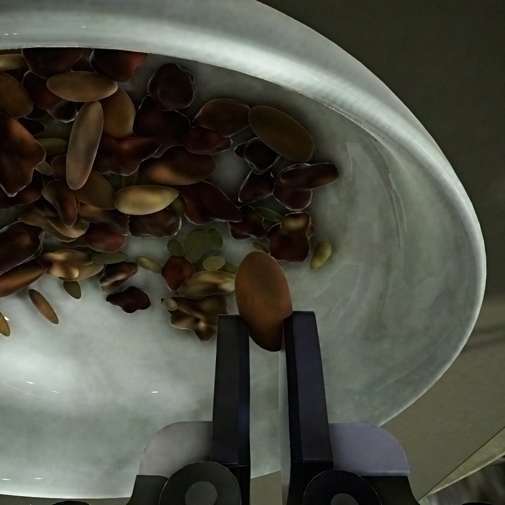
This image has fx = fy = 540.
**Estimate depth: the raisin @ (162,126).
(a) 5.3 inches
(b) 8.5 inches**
(a) 5.3 inches

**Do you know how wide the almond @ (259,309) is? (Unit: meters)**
0.011 meters.

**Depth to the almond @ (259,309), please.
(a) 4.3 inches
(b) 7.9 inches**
(a) 4.3 inches

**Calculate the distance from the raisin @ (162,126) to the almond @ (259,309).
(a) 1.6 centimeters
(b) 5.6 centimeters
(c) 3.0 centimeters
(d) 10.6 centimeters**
(b) 5.6 centimeters

